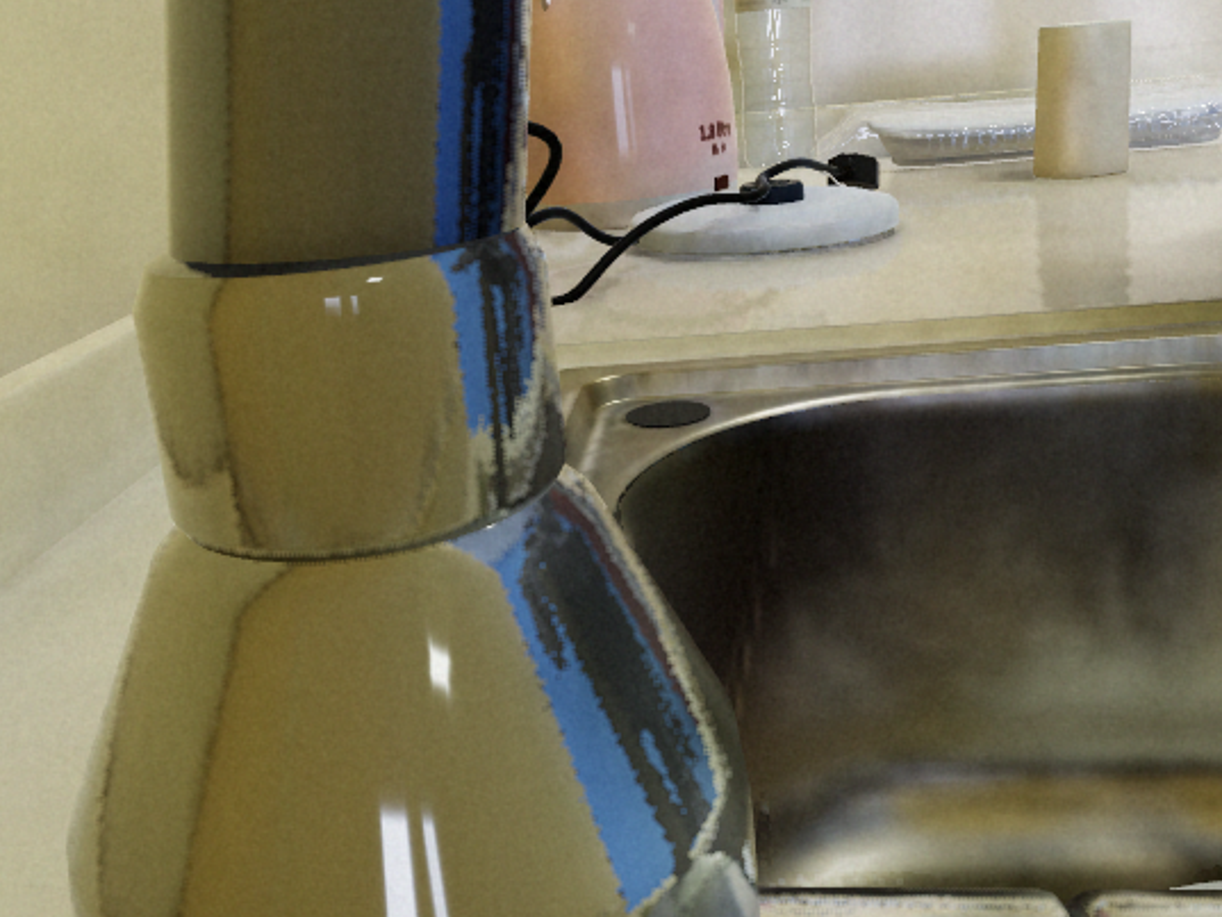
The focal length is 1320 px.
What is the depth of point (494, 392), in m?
0.069
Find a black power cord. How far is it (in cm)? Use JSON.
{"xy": [863, 176], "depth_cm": 87.9}
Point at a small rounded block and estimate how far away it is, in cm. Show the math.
Position in the image: (1075, 69)
Edges: (1082, 22), (1082, 179)
Size in the image = 179 - 22 = 157 px
Actual size: about 10.2 cm
Depth = focal length * actual size / size in the image = 1320 * 10.2 / 157 = 85.8 cm
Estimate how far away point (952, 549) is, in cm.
49.4
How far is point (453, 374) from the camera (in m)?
0.067
